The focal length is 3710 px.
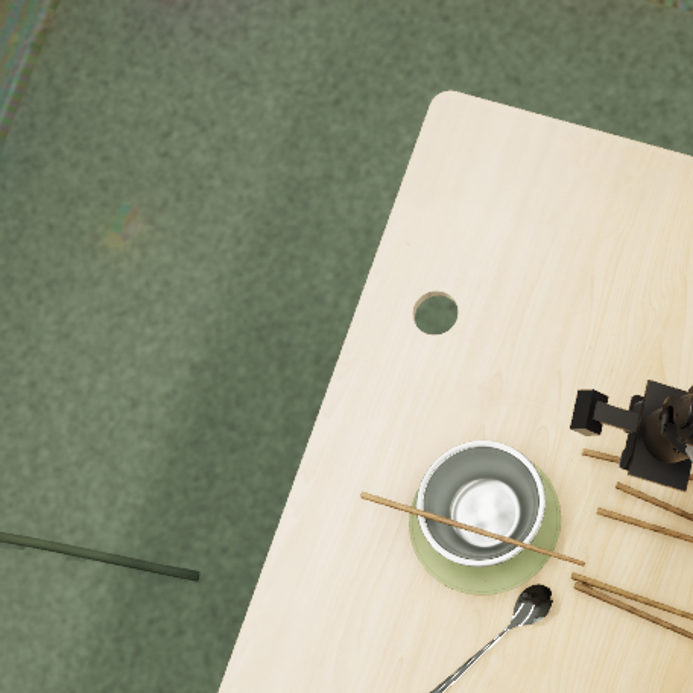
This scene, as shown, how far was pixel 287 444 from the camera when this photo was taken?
15.502 feet

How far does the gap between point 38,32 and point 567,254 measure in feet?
3.79

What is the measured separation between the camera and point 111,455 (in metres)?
4.76

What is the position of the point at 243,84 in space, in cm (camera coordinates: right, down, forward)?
(-13.5, -34.3, 487.8)

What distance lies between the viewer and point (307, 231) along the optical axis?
4804 millimetres

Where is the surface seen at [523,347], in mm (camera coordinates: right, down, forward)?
(192, 1, 4025)

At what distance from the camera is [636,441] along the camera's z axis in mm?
3798

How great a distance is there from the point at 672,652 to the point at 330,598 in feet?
1.22

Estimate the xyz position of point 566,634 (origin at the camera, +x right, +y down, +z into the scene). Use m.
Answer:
(0.233, 0.305, 3.926)

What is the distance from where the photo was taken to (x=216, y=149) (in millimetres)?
4858

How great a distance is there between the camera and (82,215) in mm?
4864

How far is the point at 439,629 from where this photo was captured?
12.961 feet

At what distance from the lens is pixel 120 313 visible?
4815 millimetres

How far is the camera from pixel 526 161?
13.406ft
